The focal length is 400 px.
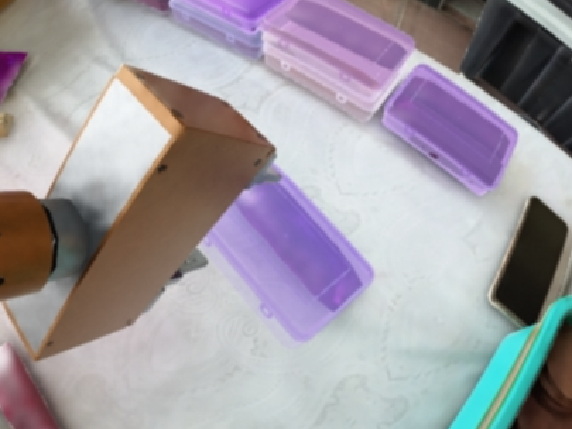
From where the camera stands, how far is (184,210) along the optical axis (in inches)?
7.06

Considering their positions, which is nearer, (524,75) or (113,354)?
(113,354)

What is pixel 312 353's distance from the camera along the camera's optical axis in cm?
35.0

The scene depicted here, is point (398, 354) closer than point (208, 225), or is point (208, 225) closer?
point (208, 225)

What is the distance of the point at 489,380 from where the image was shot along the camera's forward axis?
32.6 centimetres

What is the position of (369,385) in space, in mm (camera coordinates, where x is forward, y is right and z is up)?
(342, 80, -156)

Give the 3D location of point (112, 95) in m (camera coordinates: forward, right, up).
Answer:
(0.142, -0.067, 0.048)

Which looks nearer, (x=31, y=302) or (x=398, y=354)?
(x=31, y=302)

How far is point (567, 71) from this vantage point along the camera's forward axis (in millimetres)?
983

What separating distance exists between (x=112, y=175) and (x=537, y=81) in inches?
55.33

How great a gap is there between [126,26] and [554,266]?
631mm

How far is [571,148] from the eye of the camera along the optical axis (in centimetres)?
120.9

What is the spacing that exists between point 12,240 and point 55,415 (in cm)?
29.0

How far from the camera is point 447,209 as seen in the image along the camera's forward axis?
419 mm

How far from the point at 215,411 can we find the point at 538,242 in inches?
15.53

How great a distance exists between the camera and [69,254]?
0.143 metres

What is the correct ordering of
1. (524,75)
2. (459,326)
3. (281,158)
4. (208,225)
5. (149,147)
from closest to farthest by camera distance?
(149,147) → (208,225) → (459,326) → (281,158) → (524,75)

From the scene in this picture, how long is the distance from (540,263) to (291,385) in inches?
12.15

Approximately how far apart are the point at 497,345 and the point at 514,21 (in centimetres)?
107.9

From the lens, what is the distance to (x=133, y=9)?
0.505m

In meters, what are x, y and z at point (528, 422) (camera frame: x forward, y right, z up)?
(0.268, 0.214, -0.171)

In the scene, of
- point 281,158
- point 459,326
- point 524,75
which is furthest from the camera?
point 524,75

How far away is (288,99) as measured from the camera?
0.456 meters
